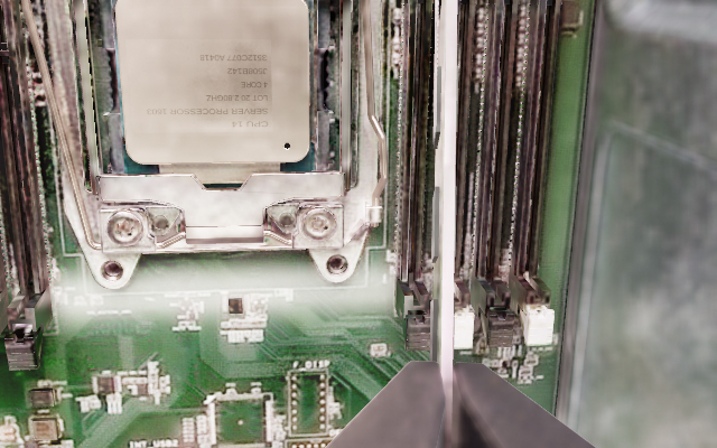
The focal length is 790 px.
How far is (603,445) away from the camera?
0.20 meters

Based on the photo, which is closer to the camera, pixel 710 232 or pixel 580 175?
pixel 710 232

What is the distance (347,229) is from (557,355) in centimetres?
7.1

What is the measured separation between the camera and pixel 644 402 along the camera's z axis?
7.00 inches

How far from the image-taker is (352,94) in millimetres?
192

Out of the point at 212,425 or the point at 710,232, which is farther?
the point at 212,425

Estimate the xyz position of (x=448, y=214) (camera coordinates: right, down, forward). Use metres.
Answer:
(0.012, -0.001, 0.105)

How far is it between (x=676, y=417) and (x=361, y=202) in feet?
0.28

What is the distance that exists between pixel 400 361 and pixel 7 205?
0.355 ft

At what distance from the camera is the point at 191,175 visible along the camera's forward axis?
0.610ft

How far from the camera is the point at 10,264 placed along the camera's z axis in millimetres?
196

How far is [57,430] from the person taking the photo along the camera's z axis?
21.0cm

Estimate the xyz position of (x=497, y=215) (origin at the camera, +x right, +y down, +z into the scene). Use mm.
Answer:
(35, -2, 199)

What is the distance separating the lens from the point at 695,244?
0.509 ft

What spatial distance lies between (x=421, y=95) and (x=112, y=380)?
0.11m

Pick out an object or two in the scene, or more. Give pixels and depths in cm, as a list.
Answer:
- memory module (449, 95): 10.7 cm

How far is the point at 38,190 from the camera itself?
19.0 cm
